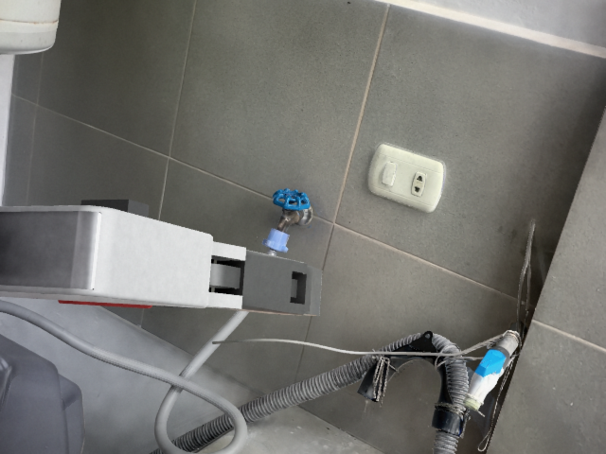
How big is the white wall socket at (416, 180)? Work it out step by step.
Physical size ≈ 11.9 cm
Edges: (370, 164), (442, 189)
Size in pixels = √((442 - 370)² + (189 - 164)²) = 76 px
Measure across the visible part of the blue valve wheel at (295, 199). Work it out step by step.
Physical size ≈ 5.9 cm
Edges: (272, 196), (309, 202)
Size in pixels = √((309 - 272)² + (202 - 196)²) = 37 px
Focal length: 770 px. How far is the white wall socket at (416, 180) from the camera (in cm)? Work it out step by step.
Distance = focal length × physical size / size in pixels = 770 × 11.9 / 76 = 120.6 cm
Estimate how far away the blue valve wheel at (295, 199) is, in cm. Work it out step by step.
Distance = focal length × physical size / size in pixels = 770 × 5.9 / 37 = 122.8 cm
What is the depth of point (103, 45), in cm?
141.8
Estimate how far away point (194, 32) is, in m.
1.31
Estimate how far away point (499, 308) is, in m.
1.11
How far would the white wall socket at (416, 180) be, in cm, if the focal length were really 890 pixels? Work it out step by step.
Distance = focal length × physical size / size in pixels = 890 × 11.9 / 76 = 139.4 cm
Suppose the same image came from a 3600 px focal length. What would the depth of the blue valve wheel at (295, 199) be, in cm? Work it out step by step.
Distance = focal length × physical size / size in pixels = 3600 × 5.9 / 37 = 574.1 cm
